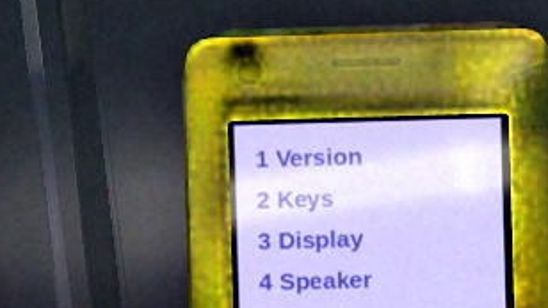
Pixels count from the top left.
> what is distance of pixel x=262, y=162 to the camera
approximately 13.5 centimetres
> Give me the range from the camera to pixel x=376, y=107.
approximately 13.3 centimetres
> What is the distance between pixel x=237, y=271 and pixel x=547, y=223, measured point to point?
approximately 4.6 centimetres
